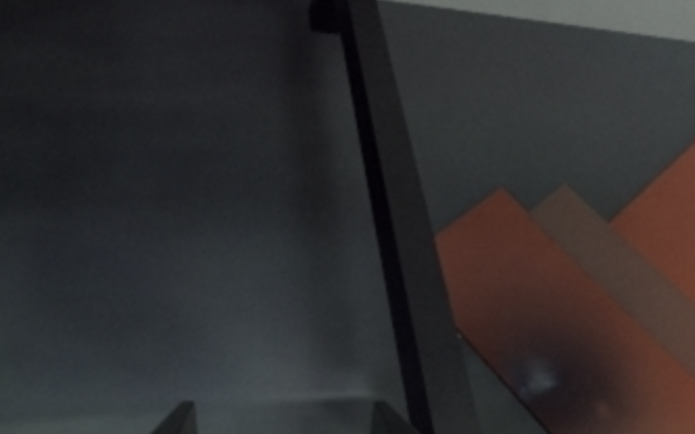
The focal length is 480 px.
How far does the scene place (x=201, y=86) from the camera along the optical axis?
0.660 meters

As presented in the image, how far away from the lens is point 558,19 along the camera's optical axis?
3.254 ft

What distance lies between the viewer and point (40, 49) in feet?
2.002

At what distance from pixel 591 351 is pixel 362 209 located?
323mm

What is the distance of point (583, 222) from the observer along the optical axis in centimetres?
72.8

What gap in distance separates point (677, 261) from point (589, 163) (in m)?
0.182

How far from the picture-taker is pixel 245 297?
20.50 inches

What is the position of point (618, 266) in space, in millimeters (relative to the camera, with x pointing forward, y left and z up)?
(704, -354, -70)

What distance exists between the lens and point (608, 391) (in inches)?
23.45

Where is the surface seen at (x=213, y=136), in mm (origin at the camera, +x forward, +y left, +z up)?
(622, 185, 105)

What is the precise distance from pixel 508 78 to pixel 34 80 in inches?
28.80

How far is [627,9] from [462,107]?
44.8cm

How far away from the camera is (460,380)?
0.397 meters

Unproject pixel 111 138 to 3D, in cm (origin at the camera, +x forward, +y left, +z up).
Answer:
(57.2, 30.4, 9.8)

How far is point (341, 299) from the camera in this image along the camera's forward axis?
55.6 cm

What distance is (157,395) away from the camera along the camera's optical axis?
440mm
